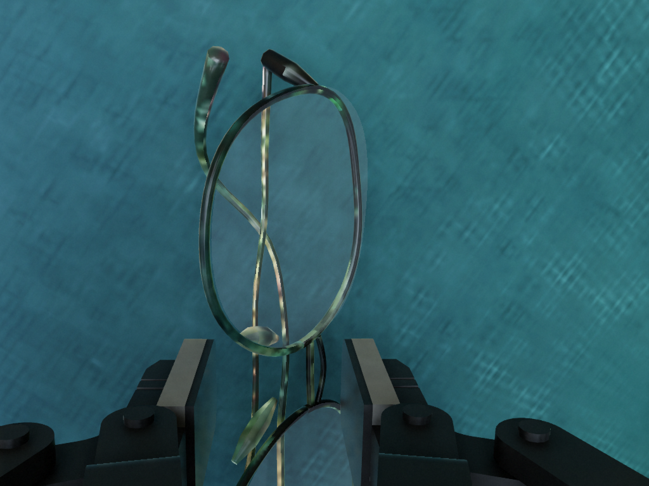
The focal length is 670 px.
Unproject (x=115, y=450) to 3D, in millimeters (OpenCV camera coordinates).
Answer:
(-31, 31, 101)

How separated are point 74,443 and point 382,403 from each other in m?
0.05

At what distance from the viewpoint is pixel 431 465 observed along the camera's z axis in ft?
0.29

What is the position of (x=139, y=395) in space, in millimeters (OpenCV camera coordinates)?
(-36, 30, 131)

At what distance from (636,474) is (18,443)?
0.09 metres

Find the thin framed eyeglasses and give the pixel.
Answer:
[306, 231]

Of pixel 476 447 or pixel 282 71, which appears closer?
pixel 476 447

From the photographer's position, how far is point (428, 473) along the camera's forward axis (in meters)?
0.09

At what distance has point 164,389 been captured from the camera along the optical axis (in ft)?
0.41

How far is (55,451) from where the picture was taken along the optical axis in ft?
0.35

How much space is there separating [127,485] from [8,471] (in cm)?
2.3

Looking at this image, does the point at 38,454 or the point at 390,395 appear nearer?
the point at 38,454

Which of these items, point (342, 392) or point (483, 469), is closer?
point (483, 469)

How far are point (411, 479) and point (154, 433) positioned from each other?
43mm

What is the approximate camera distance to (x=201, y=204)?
0.384 feet

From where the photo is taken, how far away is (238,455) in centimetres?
14.2

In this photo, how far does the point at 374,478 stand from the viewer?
0.12 metres

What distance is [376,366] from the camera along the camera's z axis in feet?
0.45
